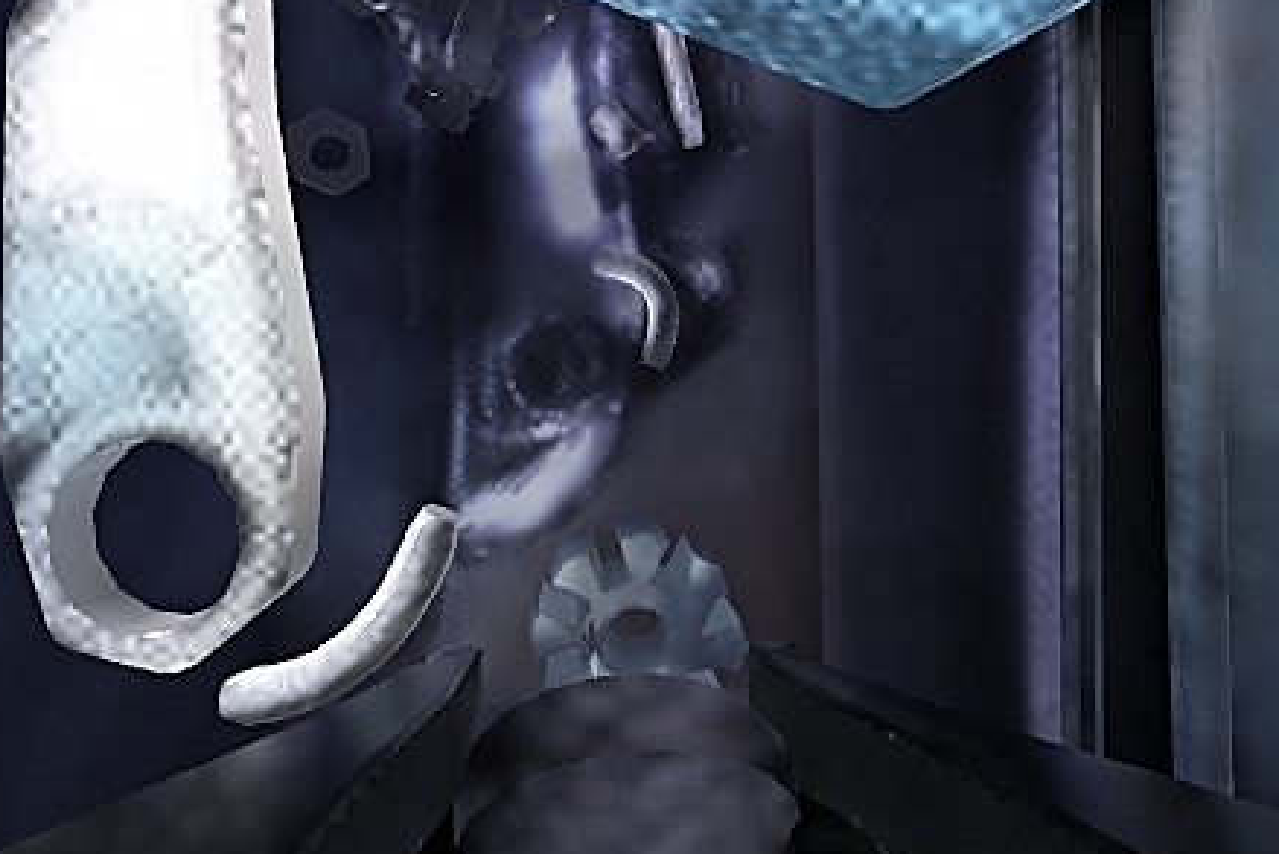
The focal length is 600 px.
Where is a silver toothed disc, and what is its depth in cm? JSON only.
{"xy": [680, 639], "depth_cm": 8.8}
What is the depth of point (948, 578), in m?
0.066
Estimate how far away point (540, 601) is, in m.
0.092
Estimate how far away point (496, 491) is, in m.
0.101
